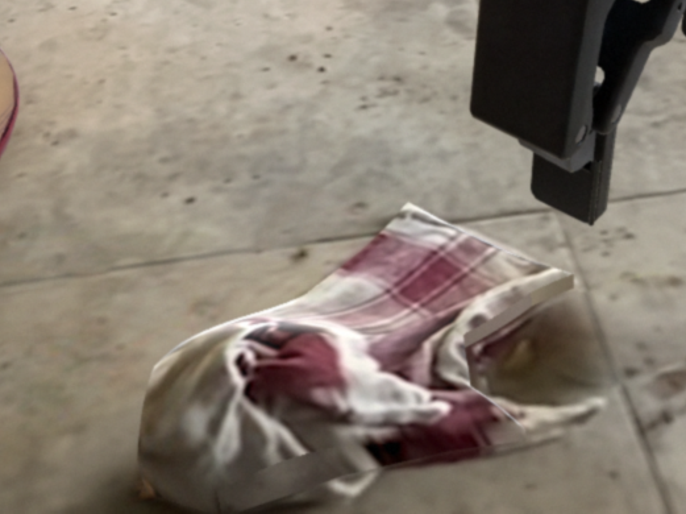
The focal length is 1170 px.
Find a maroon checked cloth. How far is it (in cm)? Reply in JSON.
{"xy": [203, 444], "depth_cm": 62.1}
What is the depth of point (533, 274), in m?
0.753
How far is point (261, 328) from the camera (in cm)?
67.8
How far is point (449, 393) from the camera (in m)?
0.664
